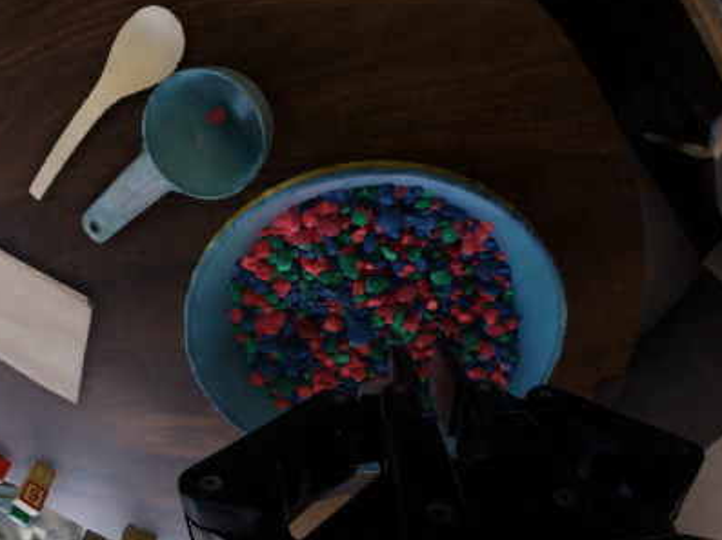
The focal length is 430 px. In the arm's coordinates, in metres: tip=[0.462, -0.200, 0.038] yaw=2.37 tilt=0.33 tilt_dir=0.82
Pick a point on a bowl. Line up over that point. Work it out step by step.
Bowl: at (537, 322)
Going straight down, the gripper lands at: (406, 309)
Error right in the image ≈ 0.063 m
Error up in the image ≈ 0.001 m
Image right, in the arm's axes = (cos(yaw), sin(yaw)) = (cos(2.37), sin(2.37)) = (-0.717, 0.697)
Image up, in the arm's axes = (-sin(yaw), cos(yaw)) = (-0.697, -0.717)
Move = error right * image right + error up * image up = 0.063 * (-0.717, 0.697) + 0.001 * (-0.697, -0.717) = (-0.046, 0.043) m
New position = tip + move = (0.462, -0.200) + (-0.046, 0.043) = (0.416, -0.157) m
Length of the move = sqrt((-0.046)^2 + 0.043^2) = 0.063 m
Lined up before moving (within 0.02 m)? 0.063 >= 0.02, so no
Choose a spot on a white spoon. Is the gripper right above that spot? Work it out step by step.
White spoon: at (151, 40)
Going straight down, the gripper lands at: (406, 309)
Error right in the image ≈ -0.127 m
Error up in the image ≈ 0.125 m
Image right, in the arm's axes = (cos(yaw), sin(yaw)) = (cos(2.37), sin(2.37)) = (-0.717, 0.697)
Image up, in the arm's axes = (-sin(yaw), cos(yaw)) = (-0.697, -0.717)
Move = error right * image right + error up * image up = -0.127 * (-0.717, 0.697) + 0.125 * (-0.697, -0.717) = (0.004, -0.178) m
New position = tip + move = (0.462, -0.200) + (0.004, -0.178) = (0.466, -0.378) m
Length of the move = sqrt(0.004^2 + (-0.178)^2) = 0.178 m
Lined up (within 0.02 m)? 0.178 >= 0.02, so no
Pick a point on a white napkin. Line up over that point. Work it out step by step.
White napkin: at (53, 333)
Going straight down, the gripper lands at: (406, 309)
Error right in the image ≈ -0.250 m
Error up in the image ≈ -0.063 m
Image right, in the arm's axes = (cos(yaw), sin(yaw)) = (cos(2.37), sin(2.37)) = (-0.717, 0.697)
Image up, in the arm's axes = (-sin(yaw), cos(yaw)) = (-0.697, -0.717)
Move = error right * image right + error up * image up = -0.250 * (-0.717, 0.697) + (-0.063) * (-0.697, -0.717) = (0.223, -0.129) m
New position = tip + move = (0.462, -0.200) + (0.223, -0.129) = (0.685, -0.329) m
Length of the move = sqrt(0.223^2 + (-0.129)^2) = 0.258 m
Lined up before moving (within 0.02 m)? 0.258 >= 0.02, so no
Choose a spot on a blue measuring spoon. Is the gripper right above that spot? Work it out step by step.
Blue measuring spoon: at (191, 171)
Going straight down, the gripper lands at: (406, 309)
Error right in the image ≈ -0.106 m
Error up in the image ≈ 0.057 m
Image right, in the arm's axes = (cos(yaw), sin(yaw)) = (cos(2.37), sin(2.37)) = (-0.717, 0.697)
Image up, in the arm's axes = (-sin(yaw), cos(yaw)) = (-0.697, -0.717)
Move = error right * image right + error up * image up = -0.106 * (-0.717, 0.697) + 0.057 * (-0.697, -0.717) = (0.036, -0.115) m
New position = tip + move = (0.462, -0.200) + (0.036, -0.115) = (0.498, -0.315) m
Length of the move = sqrt(0.036^2 + (-0.115)^2) = 0.121 m
Lined up (within 0.02 m)? 0.121 >= 0.02, so no
